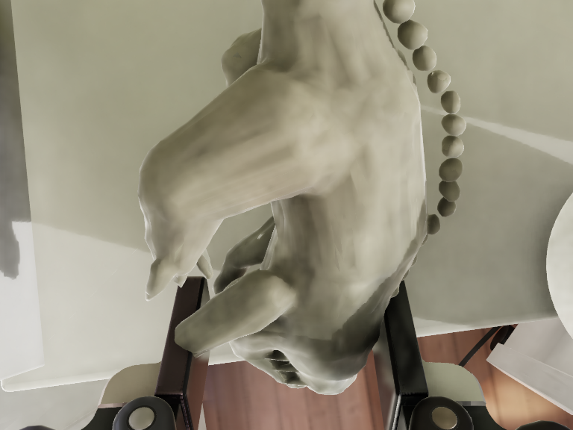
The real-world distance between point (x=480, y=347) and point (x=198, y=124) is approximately 1.021 metres.
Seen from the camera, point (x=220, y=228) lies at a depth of 0.212 metres.
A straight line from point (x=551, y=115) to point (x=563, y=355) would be 0.607 metres long.
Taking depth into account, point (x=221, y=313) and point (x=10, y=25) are 0.188 metres apart.
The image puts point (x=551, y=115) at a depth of 0.203 metres.
